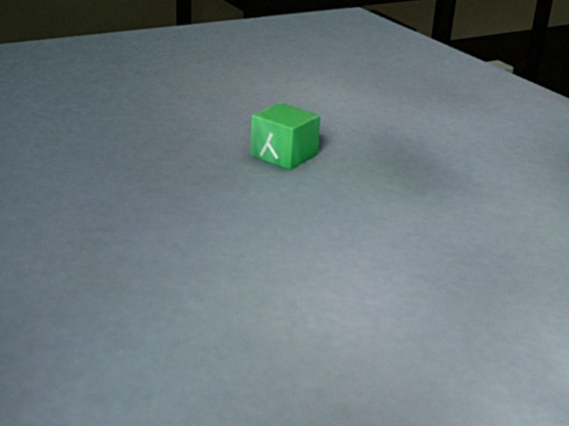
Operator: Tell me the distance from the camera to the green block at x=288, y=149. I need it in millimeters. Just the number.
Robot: 459
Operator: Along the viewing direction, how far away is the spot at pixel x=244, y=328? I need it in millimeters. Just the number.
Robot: 336
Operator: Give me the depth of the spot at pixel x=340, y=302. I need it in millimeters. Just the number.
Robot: 355
